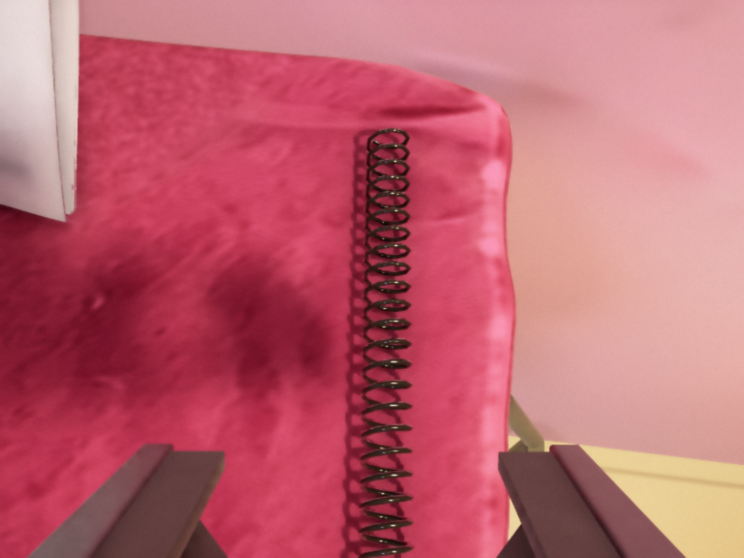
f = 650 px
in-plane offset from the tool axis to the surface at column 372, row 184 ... 0.1 inches right, 1.8 inches up
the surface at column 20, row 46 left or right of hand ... Left
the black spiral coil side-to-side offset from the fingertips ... 0.4 inches right
